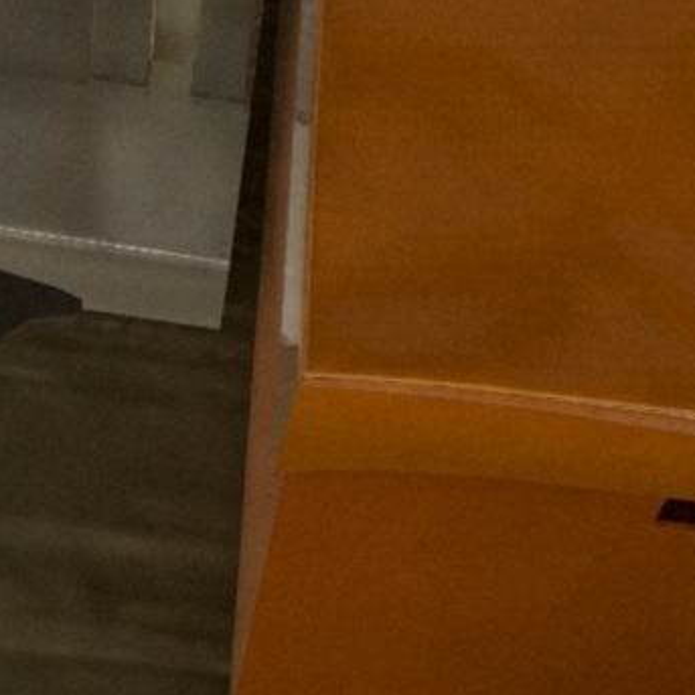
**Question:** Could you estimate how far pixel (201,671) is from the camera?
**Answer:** I'd estimate 45.4 cm.

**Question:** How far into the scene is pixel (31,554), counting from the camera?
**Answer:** Depth: 47.2 cm.

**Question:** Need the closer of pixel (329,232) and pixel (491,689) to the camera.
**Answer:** pixel (329,232)

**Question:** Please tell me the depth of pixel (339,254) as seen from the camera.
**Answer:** The camera is 35.1 cm from pixel (339,254).

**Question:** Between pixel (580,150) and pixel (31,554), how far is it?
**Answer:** 21.2 cm or so.

